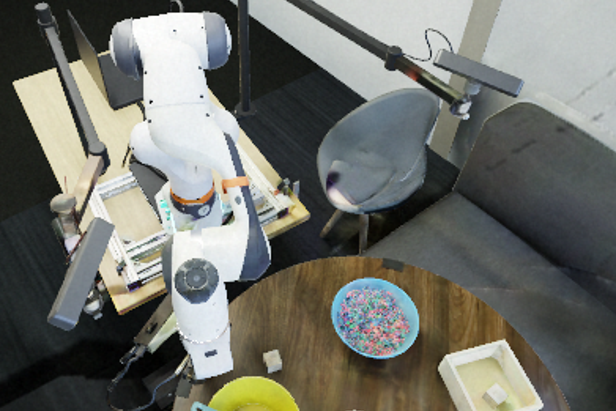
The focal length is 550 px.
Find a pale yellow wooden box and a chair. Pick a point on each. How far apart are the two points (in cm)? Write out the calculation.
Pale yellow wooden box: at (468, 364), depth: about 111.3 cm
Chair: at (386, 167), depth: about 227.3 cm
Difference across the image: about 41.7 cm
Depth difference = 227.3 - 111.3 = 116.0 cm
Total distance = sqrt(difference across the image^2 + depth difference^2) = sqrt(41.7^2 + 116.0^2) = 123.3 cm
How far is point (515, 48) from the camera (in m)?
2.319
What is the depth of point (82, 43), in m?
1.881
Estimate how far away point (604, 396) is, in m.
1.721
